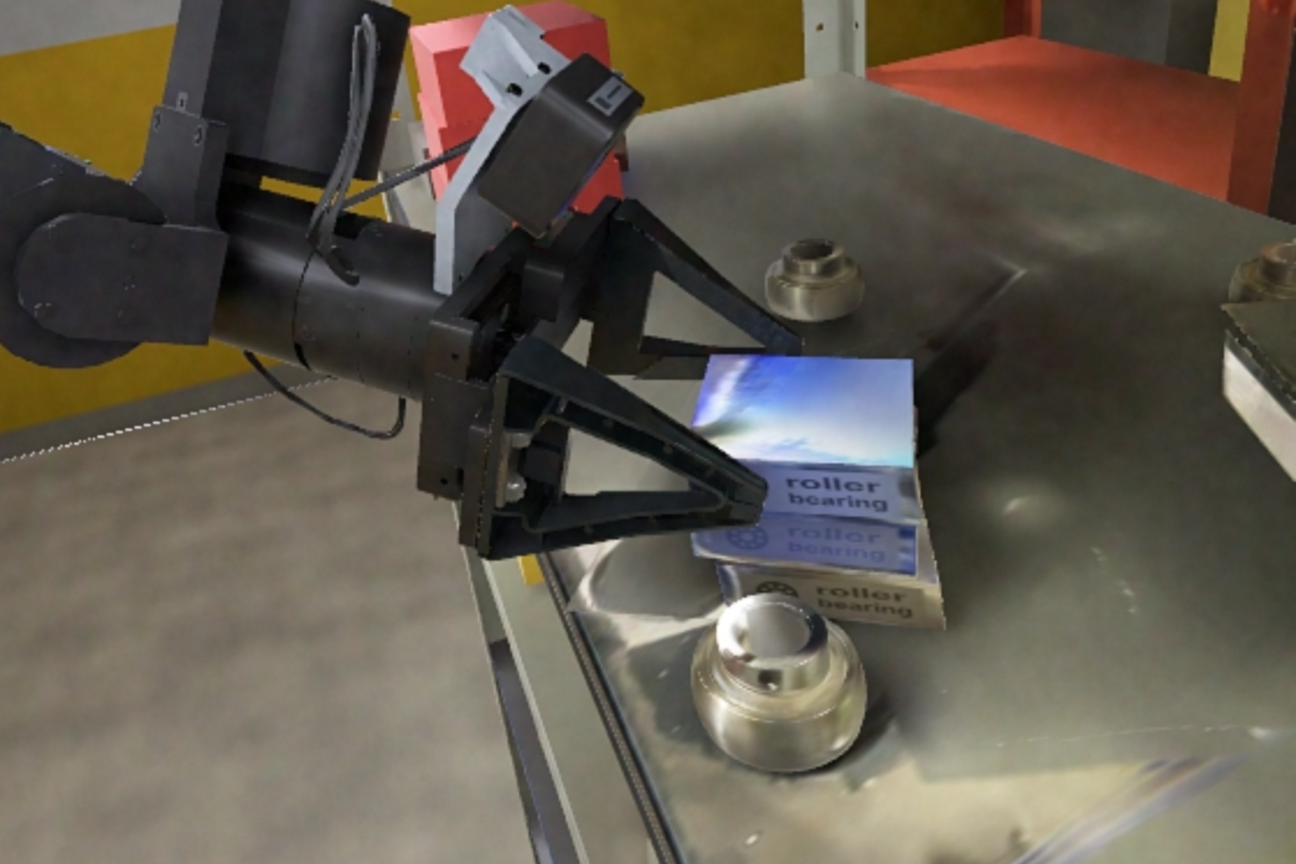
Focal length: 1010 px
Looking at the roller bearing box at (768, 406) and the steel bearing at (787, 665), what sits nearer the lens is the steel bearing.
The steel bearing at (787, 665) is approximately 4.6cm in width.
